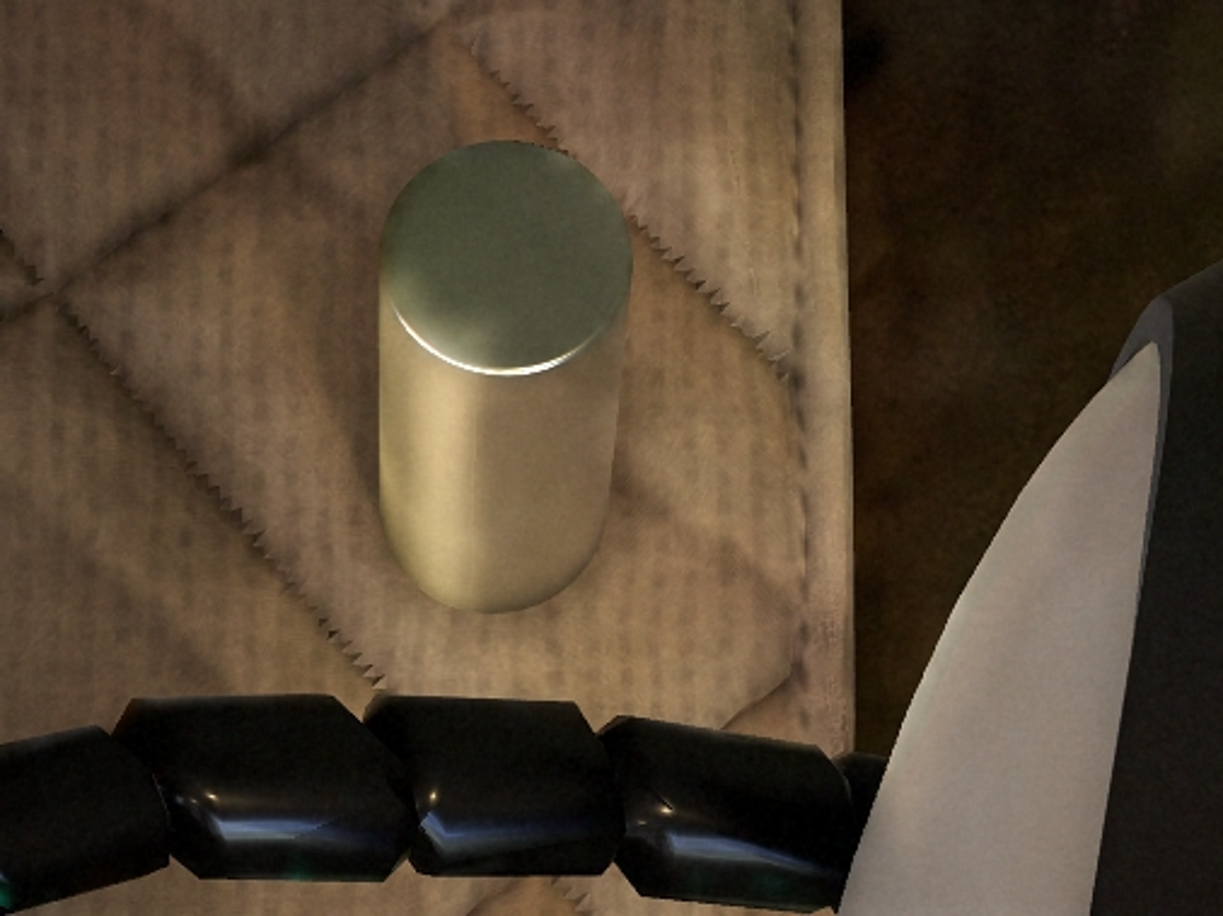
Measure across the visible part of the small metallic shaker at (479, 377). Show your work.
True size ≈ 2.4 cm
Endpoints: (380, 377), (621, 377)
Apparent size = 621 - 380 = 241 px
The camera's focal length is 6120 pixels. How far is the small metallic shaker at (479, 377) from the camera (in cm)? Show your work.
Distance = focal length × true size / apparent size = 6120 × 2.4 / 241 = 60.9 cm
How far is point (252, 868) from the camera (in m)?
0.33
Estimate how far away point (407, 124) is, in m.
0.67
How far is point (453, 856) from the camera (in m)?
0.33
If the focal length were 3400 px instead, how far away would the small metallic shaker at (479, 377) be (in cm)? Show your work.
Distance = focal length × true size / apparent size = 3400 × 2.4 / 241 = 33.9 cm
